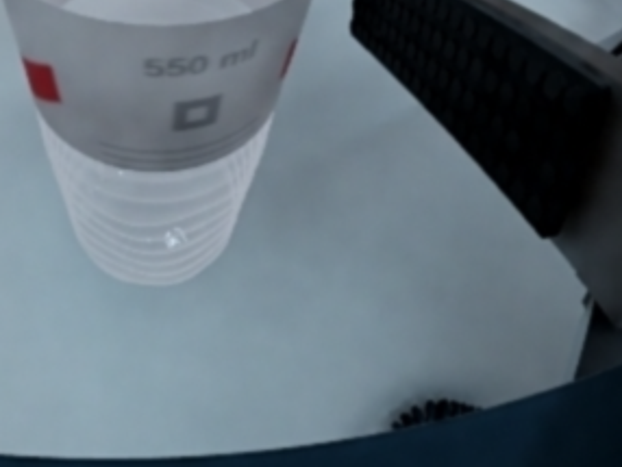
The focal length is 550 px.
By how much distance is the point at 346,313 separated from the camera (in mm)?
224

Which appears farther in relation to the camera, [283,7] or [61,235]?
[61,235]

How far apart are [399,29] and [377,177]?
15.8cm

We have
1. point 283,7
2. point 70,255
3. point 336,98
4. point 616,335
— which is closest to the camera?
point 616,335

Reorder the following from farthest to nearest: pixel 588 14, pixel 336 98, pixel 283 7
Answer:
pixel 588 14
pixel 336 98
pixel 283 7

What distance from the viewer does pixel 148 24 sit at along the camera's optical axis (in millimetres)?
74

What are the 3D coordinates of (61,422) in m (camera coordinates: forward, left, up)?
(0.179, 0.084, -0.072)

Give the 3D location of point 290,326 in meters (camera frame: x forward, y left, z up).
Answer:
(0.216, 0.007, -0.037)

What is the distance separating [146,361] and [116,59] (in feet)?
0.464

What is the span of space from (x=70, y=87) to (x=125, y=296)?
12.6 centimetres

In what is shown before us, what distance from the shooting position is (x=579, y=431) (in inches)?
0.78

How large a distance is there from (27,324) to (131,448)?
0.061 meters

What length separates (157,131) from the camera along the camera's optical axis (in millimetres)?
102

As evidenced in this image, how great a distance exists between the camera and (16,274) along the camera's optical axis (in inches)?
7.61

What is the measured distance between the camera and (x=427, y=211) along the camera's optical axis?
253 mm

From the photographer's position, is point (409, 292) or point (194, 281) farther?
point (409, 292)

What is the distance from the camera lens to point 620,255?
0.056 m

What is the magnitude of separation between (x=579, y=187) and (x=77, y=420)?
18.0 cm

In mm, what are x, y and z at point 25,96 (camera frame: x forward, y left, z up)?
(222, 130, 61)

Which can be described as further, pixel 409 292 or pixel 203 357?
pixel 409 292

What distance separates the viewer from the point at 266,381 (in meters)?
0.206

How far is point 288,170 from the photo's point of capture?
243 mm
